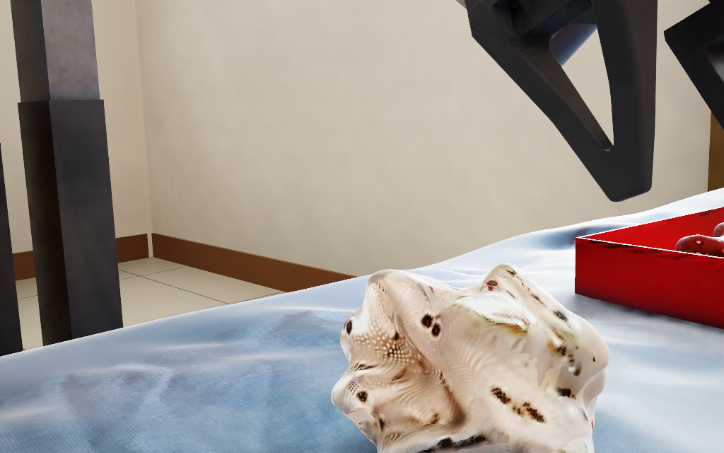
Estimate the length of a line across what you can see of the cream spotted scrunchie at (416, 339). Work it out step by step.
Real size: about 8.6 cm
Opposite edges: (347, 358), (610, 358)
Apparent size = 610 - 347 = 263 px
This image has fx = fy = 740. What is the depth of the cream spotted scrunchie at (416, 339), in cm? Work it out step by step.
Distance from the camera = focal length * real size / apparent size = 740 * 8.6 / 263 = 24.2 cm
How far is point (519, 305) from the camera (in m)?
0.24
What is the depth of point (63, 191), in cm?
66.8
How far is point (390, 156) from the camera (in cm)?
199.3
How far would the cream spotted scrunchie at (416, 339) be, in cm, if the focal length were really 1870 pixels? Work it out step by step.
Distance from the camera = focal length * real size / apparent size = 1870 * 8.6 / 263 = 61.1 cm
